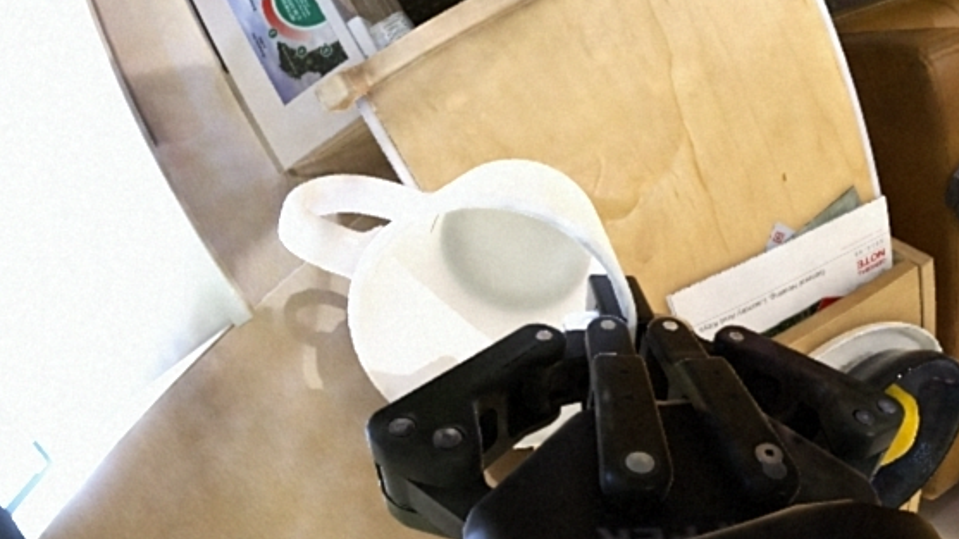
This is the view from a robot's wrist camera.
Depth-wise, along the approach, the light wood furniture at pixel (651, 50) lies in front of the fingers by 16.5 cm.
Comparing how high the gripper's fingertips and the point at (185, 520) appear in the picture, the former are higher.
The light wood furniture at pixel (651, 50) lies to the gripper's right.
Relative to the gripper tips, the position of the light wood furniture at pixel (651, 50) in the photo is higher.
